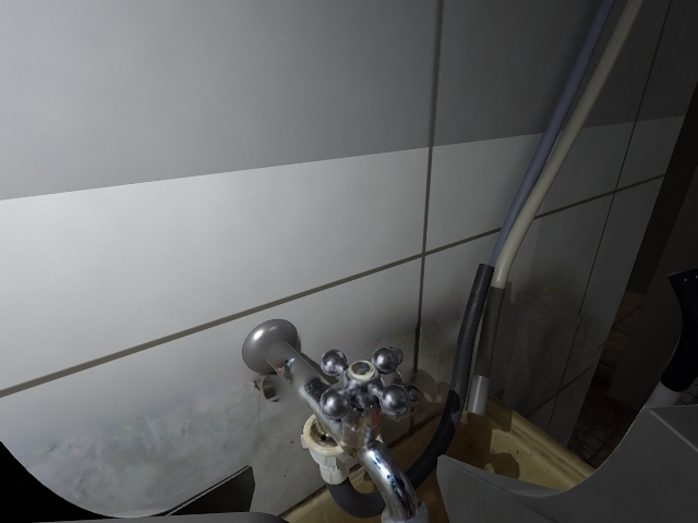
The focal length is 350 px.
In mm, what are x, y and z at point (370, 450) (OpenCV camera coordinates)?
(12, 108, 199)

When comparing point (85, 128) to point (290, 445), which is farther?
point (290, 445)

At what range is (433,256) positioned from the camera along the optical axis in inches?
14.89

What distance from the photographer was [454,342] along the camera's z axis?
0.46m

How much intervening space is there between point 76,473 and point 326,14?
0.36m

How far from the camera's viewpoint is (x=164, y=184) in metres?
0.21

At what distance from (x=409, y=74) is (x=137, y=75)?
19.6 centimetres

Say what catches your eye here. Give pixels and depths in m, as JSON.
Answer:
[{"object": "silver faucet tap", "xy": [279, 343], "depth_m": 0.282}, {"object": "drain pipe", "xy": [507, 253], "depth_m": 0.383}, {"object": "tap handle", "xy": [360, 381], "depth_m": 0.185}, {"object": "dark gray hose", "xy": [481, 287], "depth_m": 0.383}]

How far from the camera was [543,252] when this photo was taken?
51.6 cm

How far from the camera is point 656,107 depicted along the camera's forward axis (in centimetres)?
56.1

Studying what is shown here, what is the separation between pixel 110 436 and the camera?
0.25 m

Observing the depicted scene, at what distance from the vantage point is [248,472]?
0.438 ft

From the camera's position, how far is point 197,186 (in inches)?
8.81

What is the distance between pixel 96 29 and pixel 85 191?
0.08 m

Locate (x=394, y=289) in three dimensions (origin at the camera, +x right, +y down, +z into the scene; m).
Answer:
(0.047, 0.029, 0.361)

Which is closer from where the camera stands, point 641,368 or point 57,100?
point 57,100

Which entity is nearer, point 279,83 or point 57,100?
point 57,100

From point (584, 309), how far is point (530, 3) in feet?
1.90
